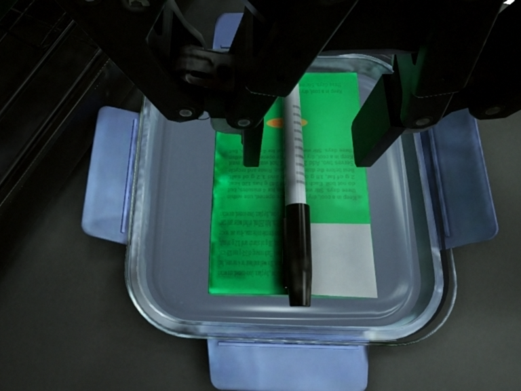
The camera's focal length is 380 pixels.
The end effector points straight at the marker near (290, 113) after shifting 0.1 cm to the left and 3.4 cm up.
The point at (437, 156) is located 9.1 cm from the end effector's fingertips.
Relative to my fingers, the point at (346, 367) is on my right.
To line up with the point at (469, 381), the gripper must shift right.
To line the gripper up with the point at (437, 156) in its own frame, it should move 8.1 cm to the right and 1.3 cm up.
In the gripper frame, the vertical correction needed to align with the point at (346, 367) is 9.5 cm down.
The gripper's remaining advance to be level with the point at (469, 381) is 5.9 cm.
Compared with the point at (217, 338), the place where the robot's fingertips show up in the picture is higher.
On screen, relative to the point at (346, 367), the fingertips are higher.
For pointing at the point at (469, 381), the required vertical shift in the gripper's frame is down.
